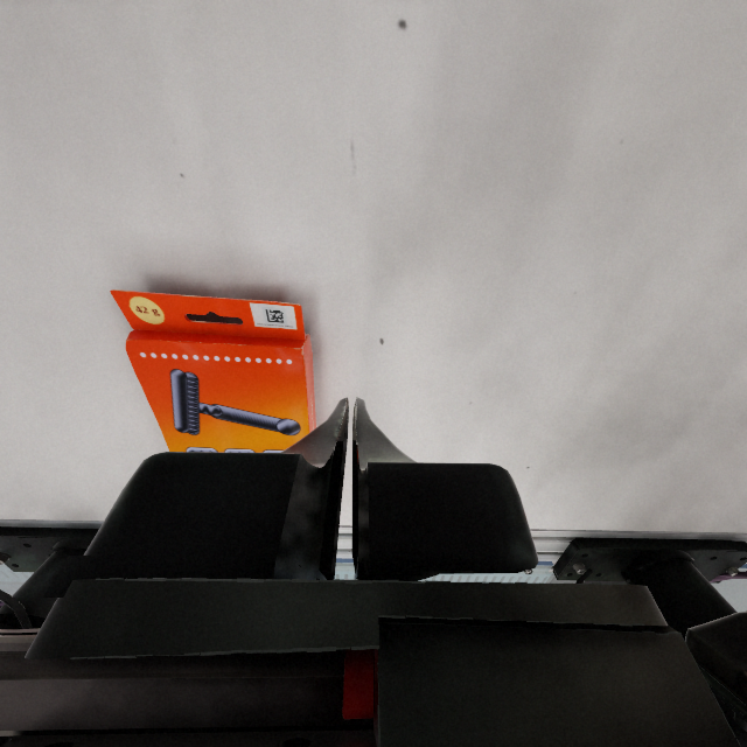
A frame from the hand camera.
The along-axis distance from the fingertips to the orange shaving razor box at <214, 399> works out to 1.4 cm.
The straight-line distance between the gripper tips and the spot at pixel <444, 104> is 14.3 cm.
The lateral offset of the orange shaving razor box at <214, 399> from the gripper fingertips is 8.8 cm to the left.
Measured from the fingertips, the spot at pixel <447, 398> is 9.1 cm away.
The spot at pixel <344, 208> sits 14.3 cm from the camera.
